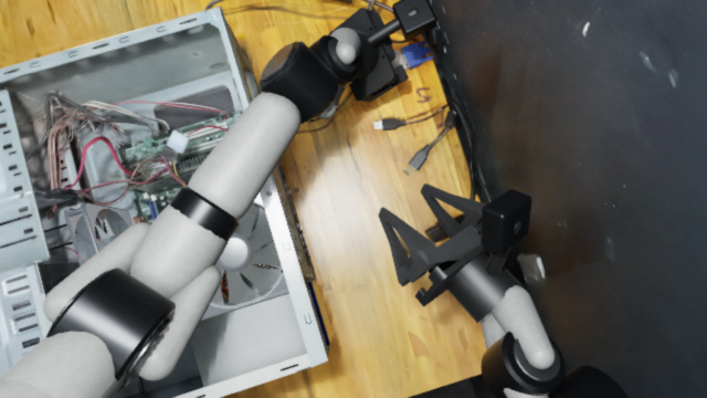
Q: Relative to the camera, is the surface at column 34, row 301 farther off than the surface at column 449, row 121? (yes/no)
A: no
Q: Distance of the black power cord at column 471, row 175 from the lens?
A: That's 0.682m.
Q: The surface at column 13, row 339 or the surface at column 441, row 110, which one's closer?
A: The surface at column 13, row 339, by the look of it.
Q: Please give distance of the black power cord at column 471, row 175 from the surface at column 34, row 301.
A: Close to 0.565m.
